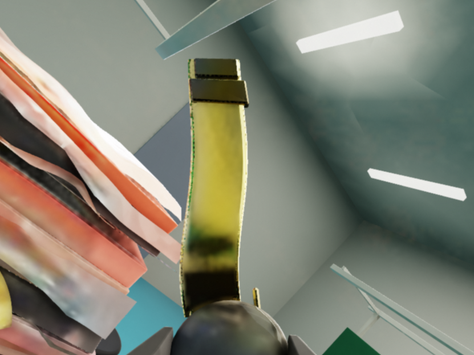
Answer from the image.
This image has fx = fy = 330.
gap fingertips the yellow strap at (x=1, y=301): 36.0 centimeters
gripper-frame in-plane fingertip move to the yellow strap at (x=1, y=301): 26.1 centimeters to the left, 13.2 centimeters down
